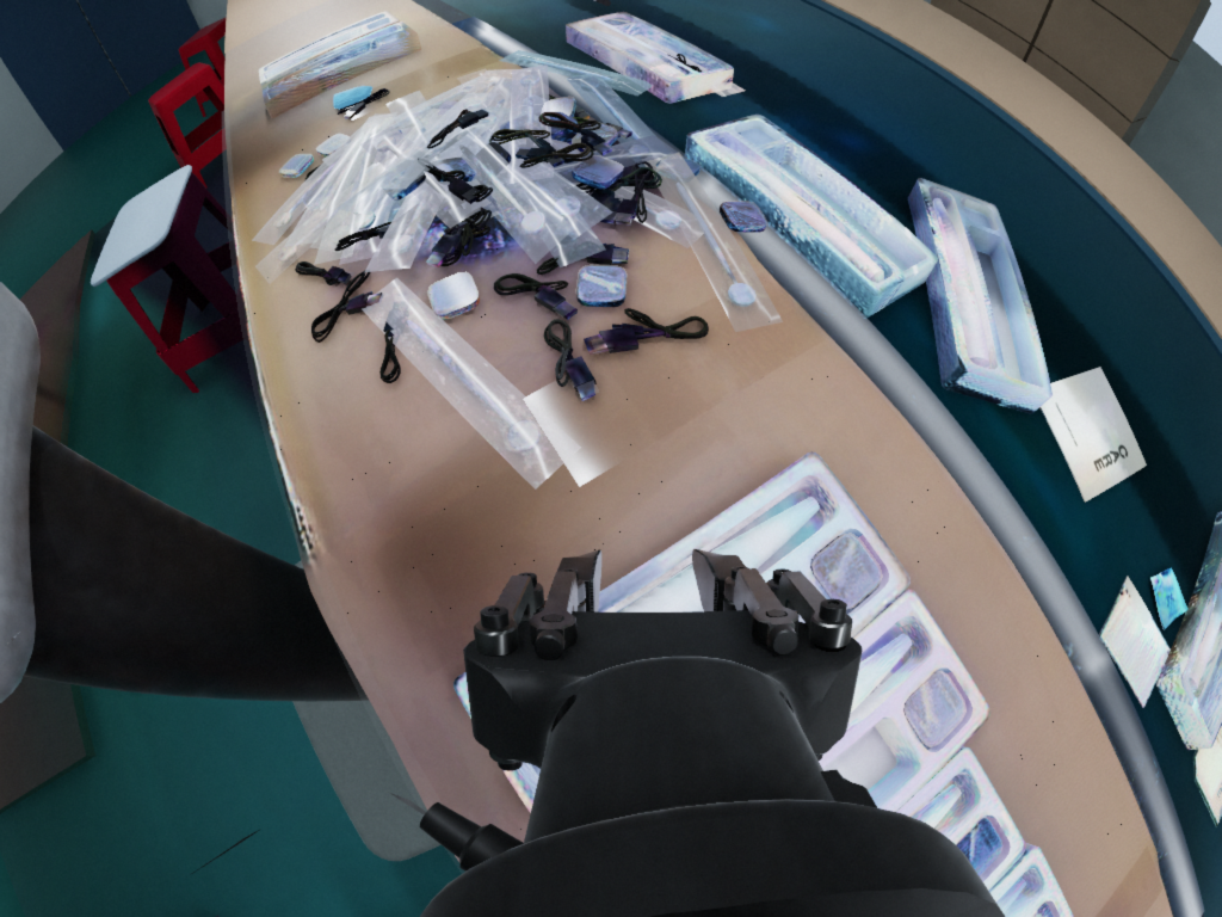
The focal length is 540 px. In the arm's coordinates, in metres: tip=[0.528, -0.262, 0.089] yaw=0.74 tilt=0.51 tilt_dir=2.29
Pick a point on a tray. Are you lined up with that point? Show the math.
Tray: pixel (977, 349)
Spot straight below the gripper: (641, 584)
Gap right in the image ≈ 0.292 m
Gap up in the image ≈ 0.179 m
Image right, in the arm's axes = (cos(yaw), sin(yaw)) = (cos(0.74), sin(0.74)) = (0.738, 0.674)
Image up, in the arm's axes = (-sin(yaw), cos(yaw)) = (-0.674, 0.738)
Move = gap right * image right + gap up * image up = 0.292 * (0.738, 0.674) + 0.179 * (-0.674, 0.738) = (0.095, 0.329) m
New position = tip + move = (0.528, -0.262) + (0.095, 0.329) = (0.623, 0.067) m
Distance to move = sqrt(0.095^2 + 0.329^2) = 0.342 m
Lined up (within 0.02 m)? 0.342 >= 0.02, so no
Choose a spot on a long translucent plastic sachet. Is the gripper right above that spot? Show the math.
Long translucent plastic sachet: pixel (508, 423)
Spot straight below the gripper: (641, 584)
Gap right in the image ≈ -0.088 m
Gap up in the image ≈ 0.114 m
Image right, in the arm's axes = (cos(yaw), sin(yaw)) = (cos(0.74), sin(0.74)) = (0.738, 0.674)
Image up, in the arm's axes = (-sin(yaw), cos(yaw)) = (-0.674, 0.738)
Move = gap right * image right + gap up * image up = -0.088 * (0.738, 0.674) + 0.114 * (-0.674, 0.738) = (-0.142, 0.025) m
New position = tip + move = (0.528, -0.262) + (-0.142, 0.025) = (0.386, -0.237) m
Distance to move = sqrt((-0.142)^2 + 0.025^2) = 0.144 m
Lined up (within 0.02 m)? 0.144 >= 0.02, so no
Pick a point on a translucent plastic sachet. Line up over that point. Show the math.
Translucent plastic sachet: pixel (407, 226)
Spot straight below the gripper: (641, 584)
Gap right in the image ≈ -0.191 m
Gap up in the image ≈ 0.292 m
Image right, in the arm's axes = (cos(yaw), sin(yaw)) = (cos(0.74), sin(0.74)) = (0.738, 0.674)
Image up, in the arm's axes = (-sin(yaw), cos(yaw)) = (-0.674, 0.738)
Move = gap right * image right + gap up * image up = -0.191 * (0.738, 0.674) + 0.292 * (-0.674, 0.738) = (-0.338, 0.087) m
New position = tip + move = (0.528, -0.262) + (-0.338, 0.087) = (0.190, -0.175) m
Distance to move = sqrt((-0.338)^2 + 0.087^2) = 0.349 m
Lined up before the move (within 0.02 m)? 0.349 >= 0.02, so no
